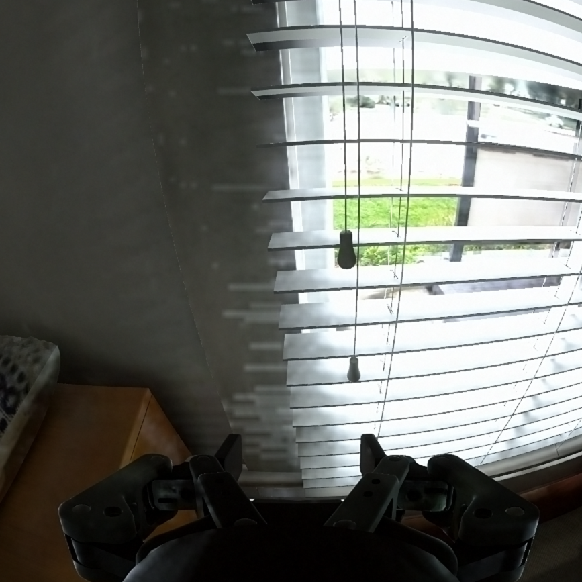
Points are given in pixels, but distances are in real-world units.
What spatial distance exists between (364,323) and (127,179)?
1.043ft

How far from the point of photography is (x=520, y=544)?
0.06m

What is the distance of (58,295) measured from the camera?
0.48 m

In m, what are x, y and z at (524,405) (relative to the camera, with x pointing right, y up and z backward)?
(0.380, -0.192, -0.451)

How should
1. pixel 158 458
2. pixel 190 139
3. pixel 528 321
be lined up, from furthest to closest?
pixel 528 321 → pixel 190 139 → pixel 158 458

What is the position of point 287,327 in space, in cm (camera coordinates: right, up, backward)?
(-0.3, -3.6, -33.8)

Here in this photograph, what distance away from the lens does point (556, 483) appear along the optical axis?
87.3 centimetres

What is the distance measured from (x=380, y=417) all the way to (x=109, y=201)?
45.4 cm

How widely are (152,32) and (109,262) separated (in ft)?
1.01

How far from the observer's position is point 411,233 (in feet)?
1.00

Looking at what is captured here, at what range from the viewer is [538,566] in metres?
0.64

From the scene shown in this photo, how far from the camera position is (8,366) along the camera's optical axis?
41.8 centimetres

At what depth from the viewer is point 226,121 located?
0.29 meters

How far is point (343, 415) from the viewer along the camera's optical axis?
448 millimetres

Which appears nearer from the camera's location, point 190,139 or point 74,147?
point 190,139

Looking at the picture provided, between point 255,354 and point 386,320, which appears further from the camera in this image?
point 255,354

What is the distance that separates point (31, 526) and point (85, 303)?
356 mm

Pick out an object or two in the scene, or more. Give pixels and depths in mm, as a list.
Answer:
- blind slat (454, 272): 322 mm
